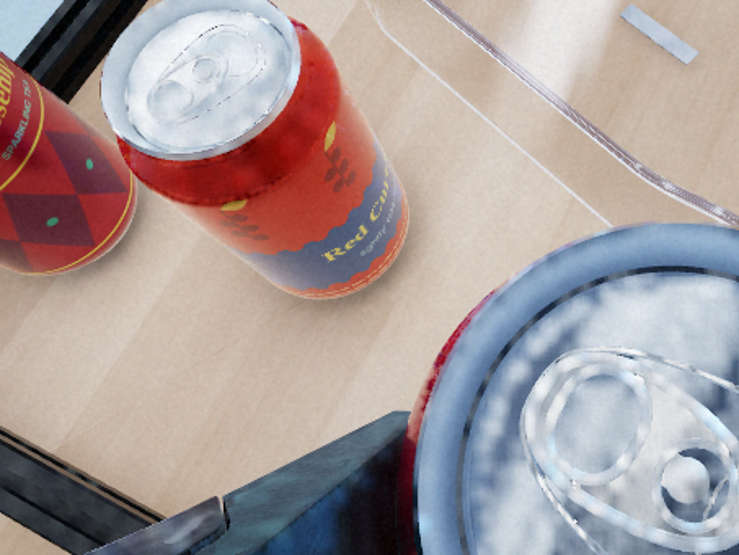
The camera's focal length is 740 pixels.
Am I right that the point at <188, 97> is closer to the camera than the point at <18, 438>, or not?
yes
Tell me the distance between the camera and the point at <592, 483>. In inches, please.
2.8
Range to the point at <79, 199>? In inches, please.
12.3
